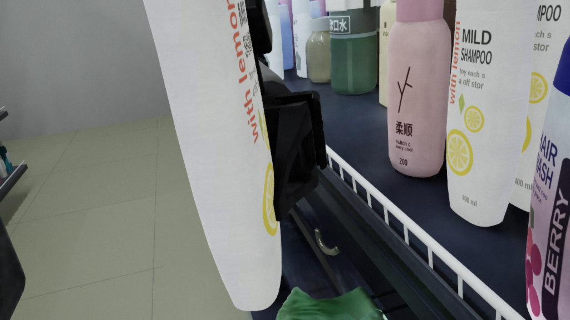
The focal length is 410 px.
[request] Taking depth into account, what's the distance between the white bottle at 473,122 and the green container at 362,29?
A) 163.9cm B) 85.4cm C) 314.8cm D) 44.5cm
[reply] D) 44.5cm
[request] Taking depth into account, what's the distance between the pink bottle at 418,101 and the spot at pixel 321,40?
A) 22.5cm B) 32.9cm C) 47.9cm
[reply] C) 47.9cm
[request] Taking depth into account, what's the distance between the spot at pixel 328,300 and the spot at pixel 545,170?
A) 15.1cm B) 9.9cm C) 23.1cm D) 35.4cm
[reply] D) 35.4cm
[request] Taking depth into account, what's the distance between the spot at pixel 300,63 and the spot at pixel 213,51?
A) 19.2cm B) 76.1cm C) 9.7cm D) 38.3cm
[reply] B) 76.1cm
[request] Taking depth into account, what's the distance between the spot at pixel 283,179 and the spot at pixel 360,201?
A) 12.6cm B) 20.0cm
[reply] A) 12.6cm
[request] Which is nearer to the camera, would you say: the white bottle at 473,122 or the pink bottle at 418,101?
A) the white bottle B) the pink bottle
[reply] A) the white bottle
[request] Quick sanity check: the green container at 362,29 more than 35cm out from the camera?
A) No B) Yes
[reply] B) Yes
